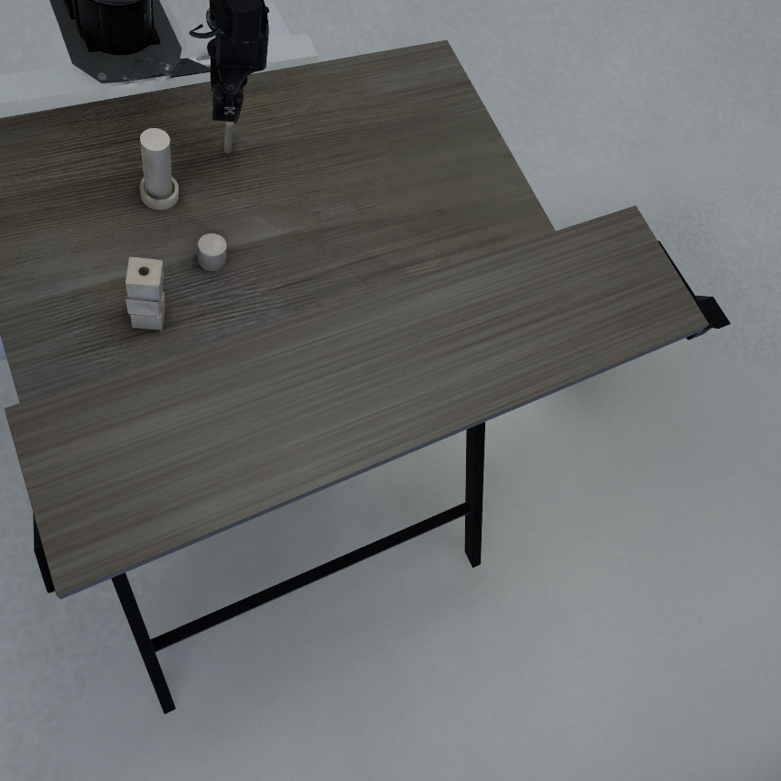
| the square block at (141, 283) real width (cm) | 3.2 |
